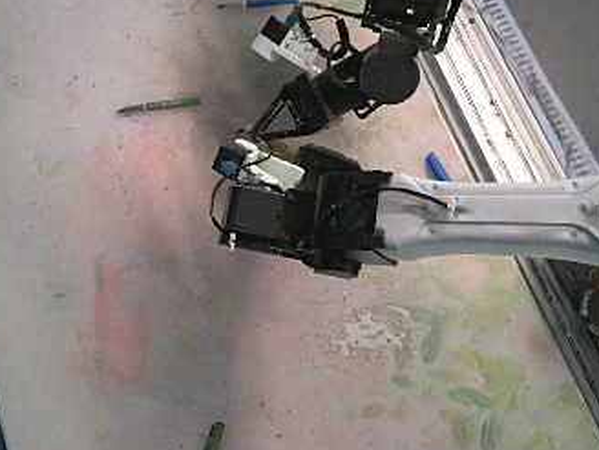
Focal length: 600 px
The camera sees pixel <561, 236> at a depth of 0.417 meters.
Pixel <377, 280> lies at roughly 0.819 meters from the camera.
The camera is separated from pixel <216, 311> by 0.803 meters.
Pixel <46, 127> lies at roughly 0.852 meters from the camera.
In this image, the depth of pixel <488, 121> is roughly 0.872 meters.
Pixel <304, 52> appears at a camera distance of 0.722 meters.
